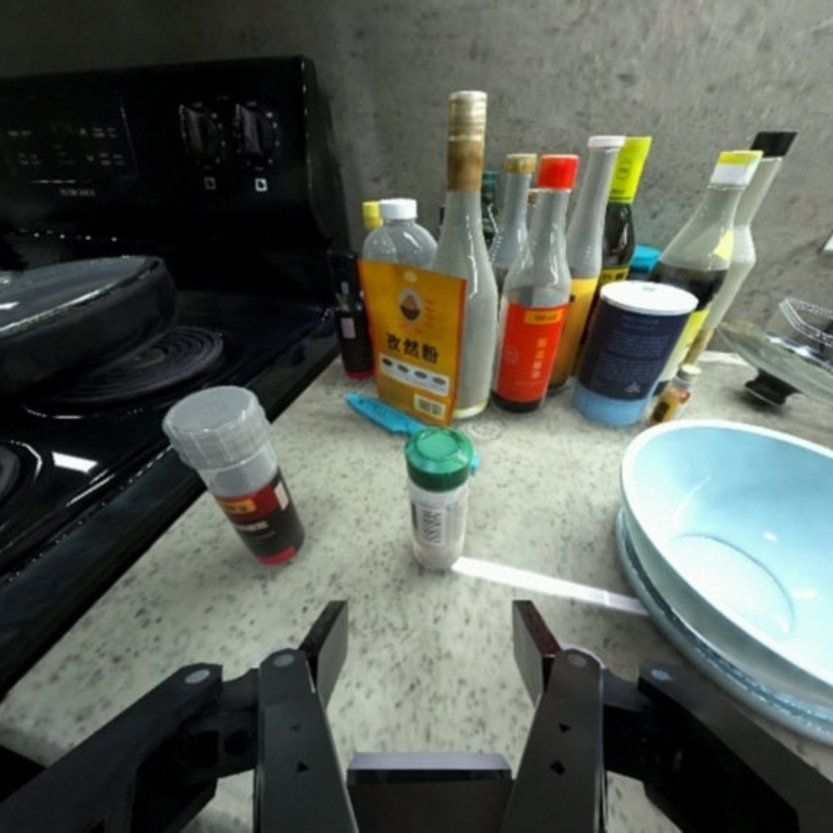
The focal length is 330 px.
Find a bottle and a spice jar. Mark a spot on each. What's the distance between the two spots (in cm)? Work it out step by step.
Bottle: at (525, 282), depth ≈ 31.3 cm
Spice jar: at (447, 534), depth ≈ 22.0 cm
Gap in the image plane ≈ 22.0 cm
Depth gap = 31.3 − 22.0 = 9.3 cm
Distance = √(gap in the image plane² + depth gap²) = √(22.0² + 9.3²) = 23.9 cm
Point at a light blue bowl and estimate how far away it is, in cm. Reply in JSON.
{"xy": [817, 584], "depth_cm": 22.6}
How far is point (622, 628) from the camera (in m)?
0.22
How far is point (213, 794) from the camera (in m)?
0.08
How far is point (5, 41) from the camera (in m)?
0.49
